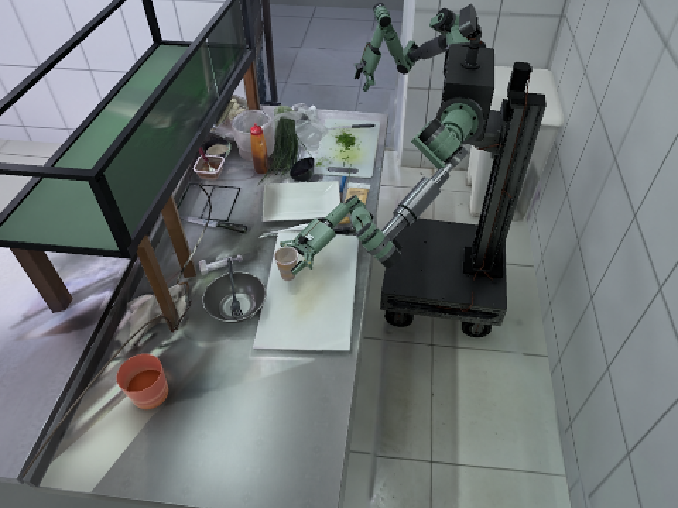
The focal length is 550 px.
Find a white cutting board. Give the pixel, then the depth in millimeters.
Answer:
[336,157], 2363 millimeters

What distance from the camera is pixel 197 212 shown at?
7.070 feet

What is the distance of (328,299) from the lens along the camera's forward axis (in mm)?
1836

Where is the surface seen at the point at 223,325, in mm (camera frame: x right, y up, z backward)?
(-371, -230, -1793)

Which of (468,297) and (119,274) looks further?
(468,297)

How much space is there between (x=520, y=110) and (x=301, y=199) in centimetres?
88.1

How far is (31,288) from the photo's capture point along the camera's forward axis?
1849mm

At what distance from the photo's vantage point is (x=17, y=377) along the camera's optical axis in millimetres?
1624

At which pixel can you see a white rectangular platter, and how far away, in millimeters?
[311,196], 2194 millimeters

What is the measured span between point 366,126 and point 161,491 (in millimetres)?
1699

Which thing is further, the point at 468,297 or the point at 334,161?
the point at 468,297

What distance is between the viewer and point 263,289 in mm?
1822

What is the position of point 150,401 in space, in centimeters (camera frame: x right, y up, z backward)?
(-52.9, -41.5, -156.4)

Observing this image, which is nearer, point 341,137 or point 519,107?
point 519,107

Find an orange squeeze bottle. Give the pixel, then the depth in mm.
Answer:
(257, 160), 2246 mm

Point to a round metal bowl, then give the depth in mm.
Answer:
[219,305], 1843 mm

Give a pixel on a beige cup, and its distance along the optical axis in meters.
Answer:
(283, 256), 1.825 meters

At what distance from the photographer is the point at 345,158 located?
7.728 ft

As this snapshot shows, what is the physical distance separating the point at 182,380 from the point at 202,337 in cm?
15.4

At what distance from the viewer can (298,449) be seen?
151.0cm

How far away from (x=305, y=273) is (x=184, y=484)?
76.7 cm

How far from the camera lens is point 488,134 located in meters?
2.052
